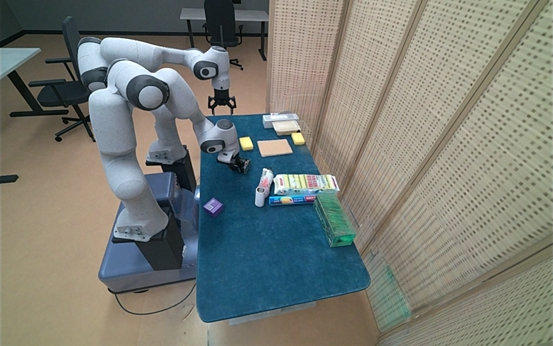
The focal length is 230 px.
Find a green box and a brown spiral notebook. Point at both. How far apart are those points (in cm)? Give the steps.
Green box: at (335, 228), depth ≈ 104.0 cm
Brown spiral notebook: at (269, 150), depth ≈ 153.2 cm
Gap in the image plane ≈ 49.9 cm
Depth gap = 153.2 - 104.0 = 49.2 cm
Distance = √(gap in the image plane² + depth gap²) = √(49.9² + 49.2²) = 70.1 cm
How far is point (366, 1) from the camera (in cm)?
131.9
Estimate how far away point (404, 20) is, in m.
1.154
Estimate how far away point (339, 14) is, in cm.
144.5
